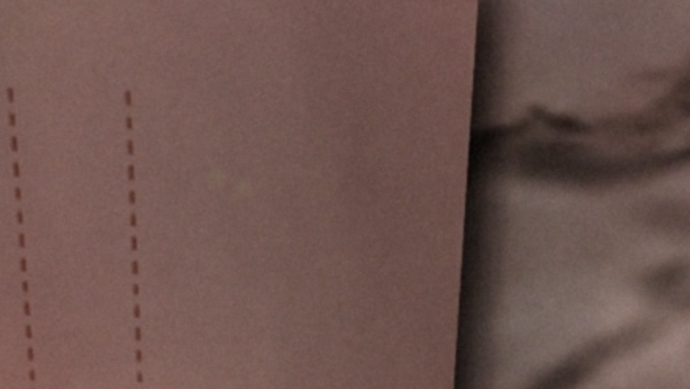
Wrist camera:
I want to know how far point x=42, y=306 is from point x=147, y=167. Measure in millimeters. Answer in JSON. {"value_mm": 14}
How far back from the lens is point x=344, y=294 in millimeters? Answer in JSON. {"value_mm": 93}
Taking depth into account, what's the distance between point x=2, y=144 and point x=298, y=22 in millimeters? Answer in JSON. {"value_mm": 24}
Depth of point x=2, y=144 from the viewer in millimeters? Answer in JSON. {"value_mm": 89}
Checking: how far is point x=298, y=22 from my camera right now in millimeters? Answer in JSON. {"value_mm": 86}
